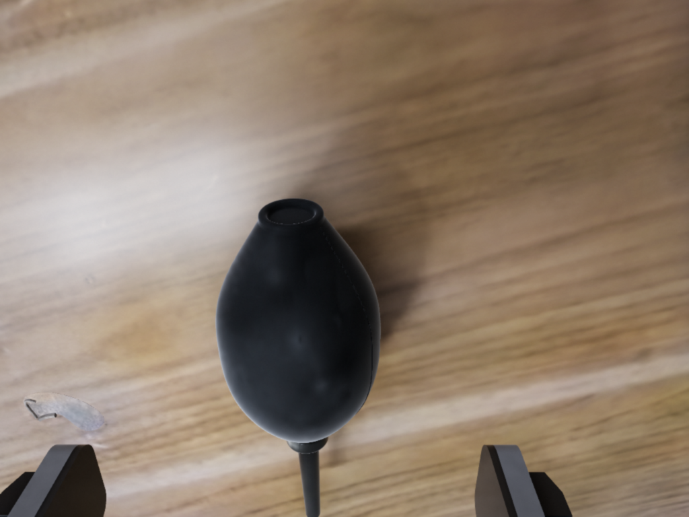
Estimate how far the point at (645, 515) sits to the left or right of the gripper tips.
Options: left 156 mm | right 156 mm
right 156 mm
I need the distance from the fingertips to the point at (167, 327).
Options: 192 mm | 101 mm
101 mm
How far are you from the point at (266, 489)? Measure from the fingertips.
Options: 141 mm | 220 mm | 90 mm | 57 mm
141 mm
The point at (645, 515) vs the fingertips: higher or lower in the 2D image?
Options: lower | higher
lower
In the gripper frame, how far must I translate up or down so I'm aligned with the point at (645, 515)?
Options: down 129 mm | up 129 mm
down 129 mm
